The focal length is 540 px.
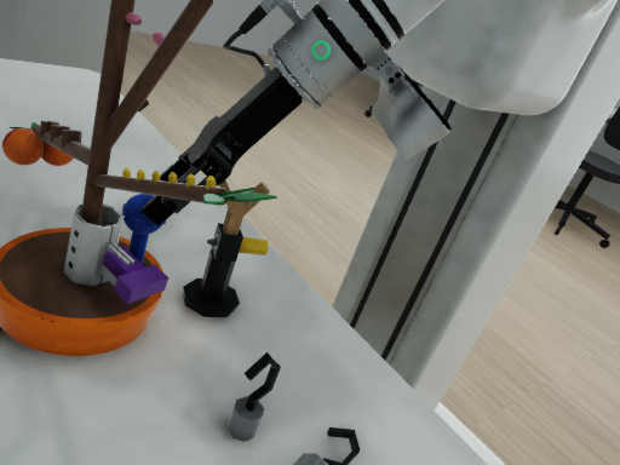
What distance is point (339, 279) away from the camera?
210.8 cm

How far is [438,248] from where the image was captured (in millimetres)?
749

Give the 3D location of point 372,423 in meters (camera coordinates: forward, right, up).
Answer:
(0.444, 0.052, -0.158)

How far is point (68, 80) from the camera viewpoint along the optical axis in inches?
35.78

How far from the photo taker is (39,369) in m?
0.385

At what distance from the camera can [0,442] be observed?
1.081ft

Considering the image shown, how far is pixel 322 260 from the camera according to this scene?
7.183 feet

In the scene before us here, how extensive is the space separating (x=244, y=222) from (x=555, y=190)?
0.427 meters

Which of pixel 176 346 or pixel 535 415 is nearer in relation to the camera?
pixel 176 346

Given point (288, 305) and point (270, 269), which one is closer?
point (288, 305)

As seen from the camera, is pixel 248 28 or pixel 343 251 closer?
pixel 248 28

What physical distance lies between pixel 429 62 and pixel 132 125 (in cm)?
49.4

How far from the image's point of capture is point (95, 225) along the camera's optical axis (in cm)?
39.7

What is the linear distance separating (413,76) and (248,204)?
0.773 feet

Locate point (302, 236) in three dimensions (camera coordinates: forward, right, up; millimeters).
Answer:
(2315, -34, -18)

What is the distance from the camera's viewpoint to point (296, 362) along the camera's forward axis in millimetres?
478

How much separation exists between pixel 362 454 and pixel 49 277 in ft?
0.914
